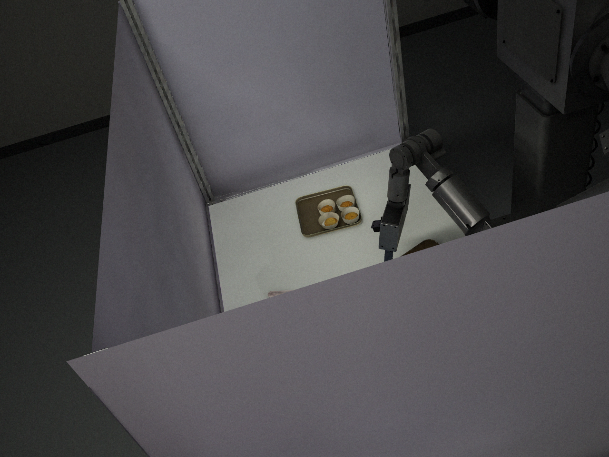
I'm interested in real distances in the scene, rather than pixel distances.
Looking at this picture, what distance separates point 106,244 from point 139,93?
0.703m

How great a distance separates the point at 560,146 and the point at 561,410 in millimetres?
786

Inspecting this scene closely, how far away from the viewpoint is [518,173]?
1.629 meters

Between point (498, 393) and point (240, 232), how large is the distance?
1.108 metres

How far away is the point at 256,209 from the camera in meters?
1.863

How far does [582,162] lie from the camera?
1.510m

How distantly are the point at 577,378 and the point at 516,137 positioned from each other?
34.88 inches

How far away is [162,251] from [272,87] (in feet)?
2.719

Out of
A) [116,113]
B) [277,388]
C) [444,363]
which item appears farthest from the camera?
[116,113]

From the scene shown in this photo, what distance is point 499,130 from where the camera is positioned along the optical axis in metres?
3.115

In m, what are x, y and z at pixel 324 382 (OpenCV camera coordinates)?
(0.025, 0.191, 0.708)

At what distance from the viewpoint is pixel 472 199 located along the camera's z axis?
4.037ft

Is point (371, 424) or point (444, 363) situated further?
point (371, 424)

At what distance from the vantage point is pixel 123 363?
0.604m

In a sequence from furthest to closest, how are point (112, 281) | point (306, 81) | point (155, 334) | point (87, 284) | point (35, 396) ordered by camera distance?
point (87, 284) → point (35, 396) → point (306, 81) → point (112, 281) → point (155, 334)

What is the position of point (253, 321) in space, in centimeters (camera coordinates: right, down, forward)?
(-5.4, 9.8, 60.6)

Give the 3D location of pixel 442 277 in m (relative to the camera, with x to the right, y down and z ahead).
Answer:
(0.152, 0.054, 0.628)

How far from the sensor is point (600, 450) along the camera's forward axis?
1048 mm

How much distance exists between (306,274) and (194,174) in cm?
58.4

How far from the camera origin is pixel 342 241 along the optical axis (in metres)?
1.673

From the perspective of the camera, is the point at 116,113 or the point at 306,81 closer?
the point at 116,113

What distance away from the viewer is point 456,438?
885 millimetres
